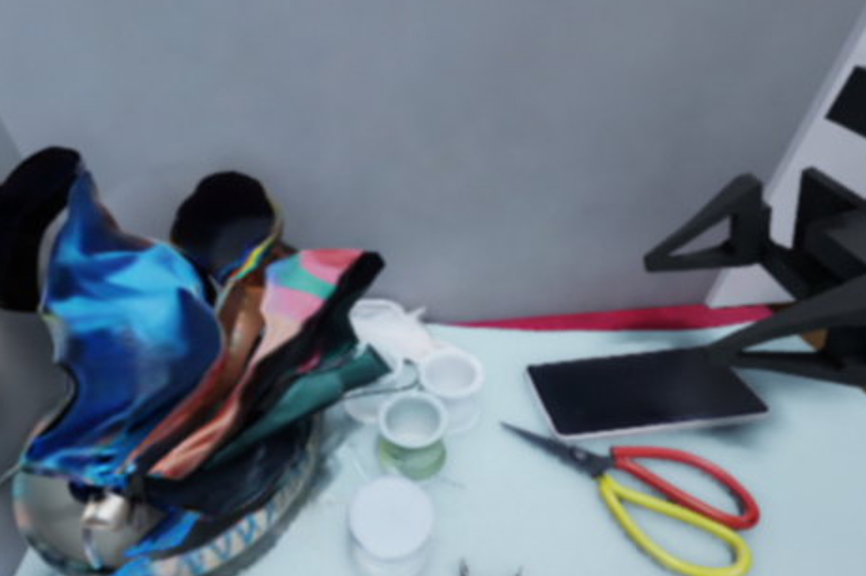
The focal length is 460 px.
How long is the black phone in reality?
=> It comes to about 16.8 cm.
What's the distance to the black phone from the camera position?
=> It's about 36.6 cm away.
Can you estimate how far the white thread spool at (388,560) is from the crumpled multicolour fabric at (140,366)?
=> They're about 16.7 cm apart.
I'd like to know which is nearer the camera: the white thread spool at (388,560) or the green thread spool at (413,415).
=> The white thread spool, I think.
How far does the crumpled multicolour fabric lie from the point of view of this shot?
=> Looks like 23.0 cm.
